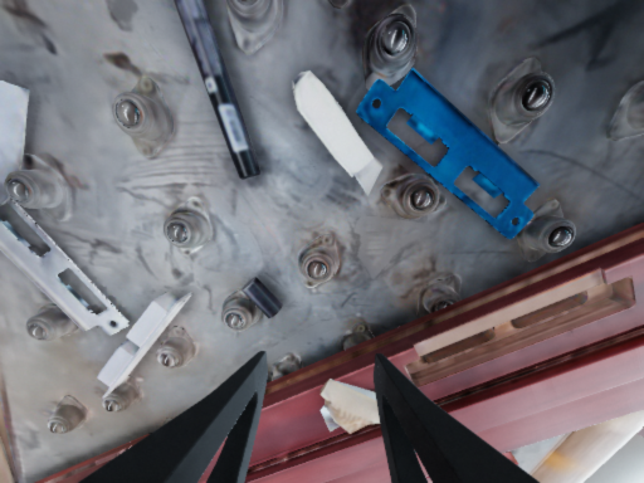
how far away is the black marker cap near x=263, y=294 from the camera in this shot
Options: 0.34 m | 1.47 m | 0.17 m | 0.71 m
0.17 m

What's the camera's distance to the whitish metal strip near x=154, y=328?
Options: 0.17 m | 0.08 m
0.17 m

Is the white wrapped blade near x=344, y=142 nearer the camera than the silver strike plate near x=16, y=250 is?
Options: No | Yes
Yes

Give me the depth of the blue strike plate near x=502, y=169.
Options: 0.23 m | 0.36 m | 0.15 m | 0.58 m
0.15 m

Between the point at x=126, y=364 and the point at x=406, y=112, which is nearer the lens?
Options: the point at x=406, y=112 | the point at x=126, y=364
the point at x=406, y=112

